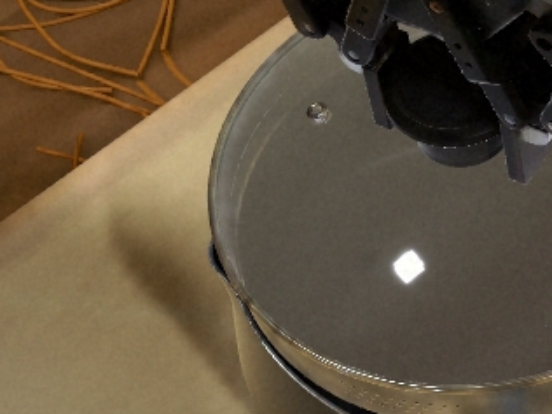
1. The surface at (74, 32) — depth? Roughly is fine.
1.95m.
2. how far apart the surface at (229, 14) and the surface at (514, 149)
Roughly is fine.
1.23m.
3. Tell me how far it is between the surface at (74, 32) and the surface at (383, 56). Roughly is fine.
1.22m.
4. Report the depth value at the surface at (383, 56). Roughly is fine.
0.76m.
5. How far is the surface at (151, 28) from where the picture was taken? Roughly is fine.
1.95m.
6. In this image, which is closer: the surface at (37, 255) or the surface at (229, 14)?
The surface at (37, 255).
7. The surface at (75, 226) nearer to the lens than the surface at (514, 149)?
No.
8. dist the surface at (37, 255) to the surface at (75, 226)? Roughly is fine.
0.02m.
